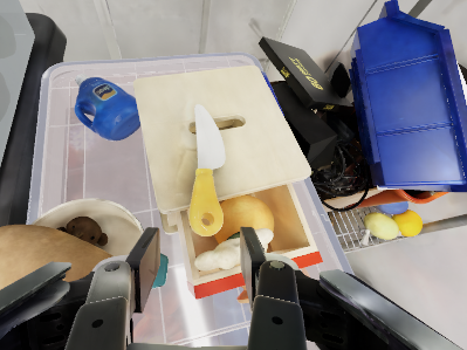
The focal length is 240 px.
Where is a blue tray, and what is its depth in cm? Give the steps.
Location: (389, 86)
Edges: (385, 1), (429, 190)
Apparent size = sqrt((429 - 385)^2 + (190 - 1)^2) = 194 px
Physical size ≈ 36.9 cm
Depth = focal length * physical size / apparent size = 240 * 36.9 / 194 = 45.6 cm
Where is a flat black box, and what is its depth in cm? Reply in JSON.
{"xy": [289, 56], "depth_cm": 60.0}
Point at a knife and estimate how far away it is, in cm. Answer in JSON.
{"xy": [200, 199], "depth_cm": 18.4}
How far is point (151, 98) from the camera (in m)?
0.244
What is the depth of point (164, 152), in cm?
21.7
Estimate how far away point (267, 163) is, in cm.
22.5
